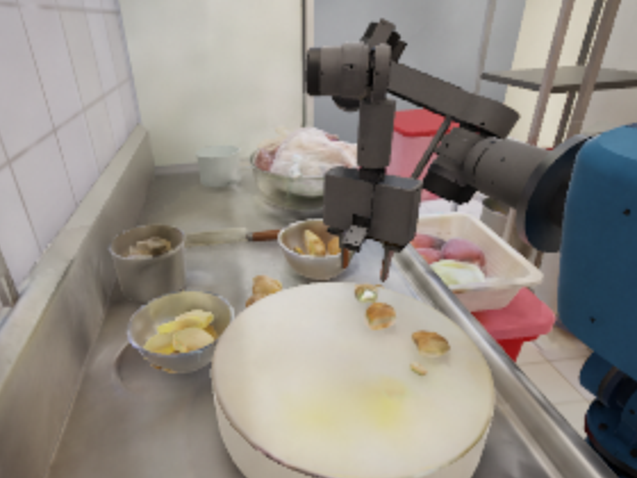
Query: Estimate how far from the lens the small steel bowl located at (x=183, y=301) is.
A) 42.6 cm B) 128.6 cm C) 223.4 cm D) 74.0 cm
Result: D) 74.0 cm
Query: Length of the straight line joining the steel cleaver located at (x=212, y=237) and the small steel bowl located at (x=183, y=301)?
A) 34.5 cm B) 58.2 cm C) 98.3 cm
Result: A) 34.5 cm
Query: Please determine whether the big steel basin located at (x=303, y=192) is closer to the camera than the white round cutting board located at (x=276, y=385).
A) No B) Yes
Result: A) No
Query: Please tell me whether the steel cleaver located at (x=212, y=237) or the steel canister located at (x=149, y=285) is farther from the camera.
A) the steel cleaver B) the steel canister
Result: A) the steel cleaver
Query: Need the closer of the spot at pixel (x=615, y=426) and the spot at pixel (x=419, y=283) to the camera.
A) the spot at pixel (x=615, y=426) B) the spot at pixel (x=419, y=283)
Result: A) the spot at pixel (x=615, y=426)
